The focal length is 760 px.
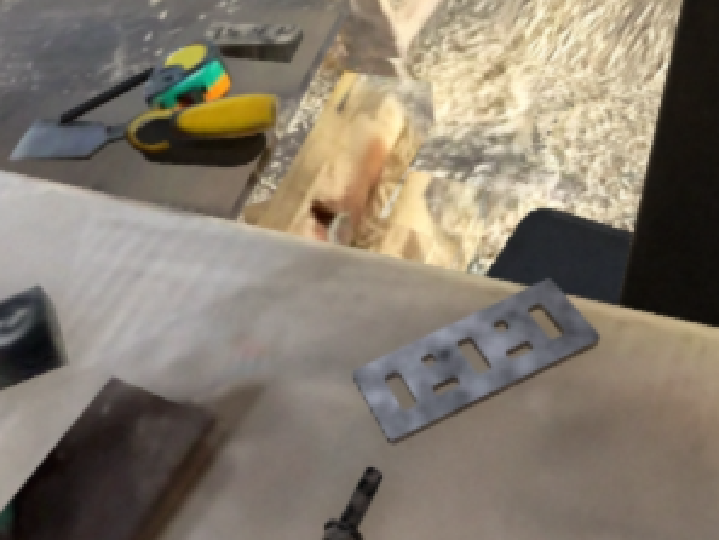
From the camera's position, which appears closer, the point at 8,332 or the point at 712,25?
the point at 8,332

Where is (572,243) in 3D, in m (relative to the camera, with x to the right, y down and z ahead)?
(0.295, -0.035, 1.087)

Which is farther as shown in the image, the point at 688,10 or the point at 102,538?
the point at 688,10

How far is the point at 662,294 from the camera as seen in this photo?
73.5cm

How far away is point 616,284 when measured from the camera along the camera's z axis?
3.388 ft

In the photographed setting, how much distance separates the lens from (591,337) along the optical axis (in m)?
0.22

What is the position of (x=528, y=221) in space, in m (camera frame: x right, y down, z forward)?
(0.244, -0.068, 1.130)

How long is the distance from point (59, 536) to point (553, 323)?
15.5 centimetres

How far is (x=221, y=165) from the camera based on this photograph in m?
0.54

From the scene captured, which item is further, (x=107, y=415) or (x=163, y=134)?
(x=163, y=134)

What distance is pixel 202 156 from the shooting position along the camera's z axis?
53.8 centimetres

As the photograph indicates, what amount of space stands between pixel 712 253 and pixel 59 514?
0.60m

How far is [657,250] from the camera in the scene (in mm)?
698

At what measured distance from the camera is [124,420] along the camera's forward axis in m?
0.23

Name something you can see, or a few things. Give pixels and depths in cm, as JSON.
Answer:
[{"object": "slotted metal plate", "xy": [512, 340], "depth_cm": 22.5}]

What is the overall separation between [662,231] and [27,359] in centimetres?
57.8

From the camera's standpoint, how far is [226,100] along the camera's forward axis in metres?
0.51
